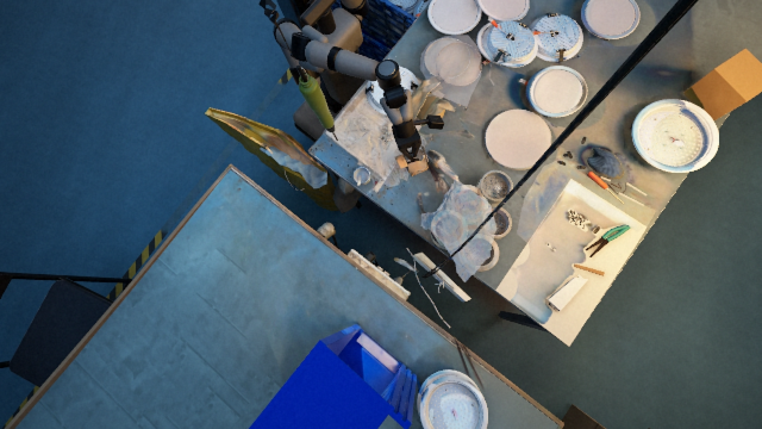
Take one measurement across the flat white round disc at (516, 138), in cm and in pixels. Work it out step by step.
Real size ~ 20.2 cm
Endpoints: (494, 161), (539, 116)
Apparent size = sqrt((539 - 494)**2 + (161 - 116)**2) = 64 px
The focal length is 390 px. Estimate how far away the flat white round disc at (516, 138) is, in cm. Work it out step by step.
Depth = focal length * real size / apparent size = 390 * 20.2 / 64 = 123.1 cm
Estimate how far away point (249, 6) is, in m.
2.406
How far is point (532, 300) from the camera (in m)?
1.109
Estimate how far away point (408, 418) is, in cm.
70.2
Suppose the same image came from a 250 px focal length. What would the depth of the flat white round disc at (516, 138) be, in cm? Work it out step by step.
Depth = focal length * real size / apparent size = 250 * 20.2 / 64 = 78.9 cm
